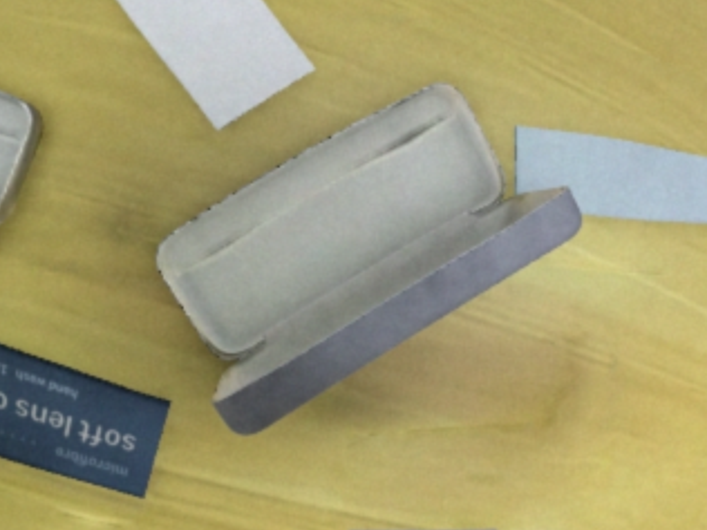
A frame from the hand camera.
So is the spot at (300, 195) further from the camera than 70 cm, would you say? No
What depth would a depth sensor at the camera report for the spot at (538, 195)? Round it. Approximately 24 cm
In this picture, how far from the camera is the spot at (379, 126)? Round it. Approximately 27 cm
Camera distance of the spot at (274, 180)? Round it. Approximately 27 cm
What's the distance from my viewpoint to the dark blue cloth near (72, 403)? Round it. Approximately 26 cm
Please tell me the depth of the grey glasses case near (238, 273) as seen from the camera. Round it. Approximately 27 cm
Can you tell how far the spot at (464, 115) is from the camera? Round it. Approximately 27 cm
